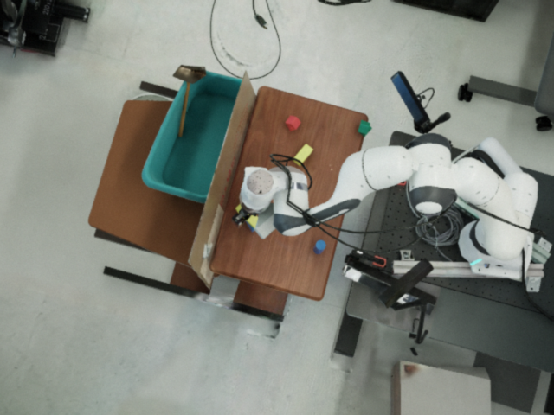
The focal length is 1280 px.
camera range to the spot at pixel column 221, row 175:
3.74 meters.
the coiled grey cable at column 442, row 241 camera range:
3.85 meters.
farther from lens, the spot at pixel column 48, row 16 or the spot at pixel column 312, row 218:
The spot at pixel column 48, row 16.
